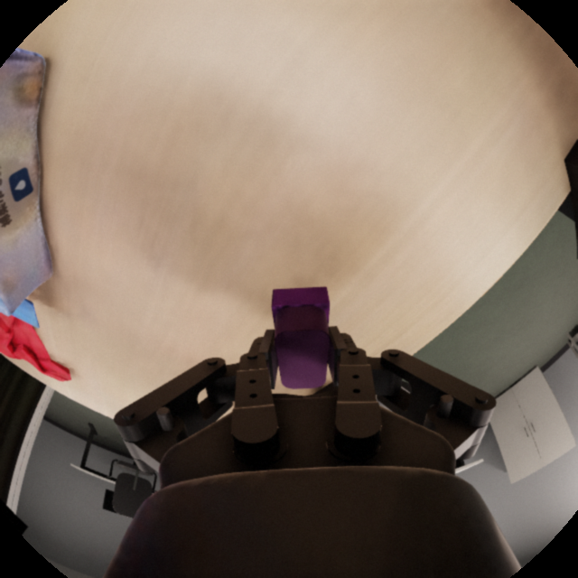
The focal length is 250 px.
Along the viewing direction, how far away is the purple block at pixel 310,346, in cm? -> 12.9 cm
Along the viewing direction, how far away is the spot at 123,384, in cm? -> 30.9 cm
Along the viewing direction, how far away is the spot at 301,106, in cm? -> 11.8 cm
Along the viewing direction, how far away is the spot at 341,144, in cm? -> 13.3 cm
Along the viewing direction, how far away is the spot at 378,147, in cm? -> 13.4 cm
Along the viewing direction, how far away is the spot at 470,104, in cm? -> 10.7 cm
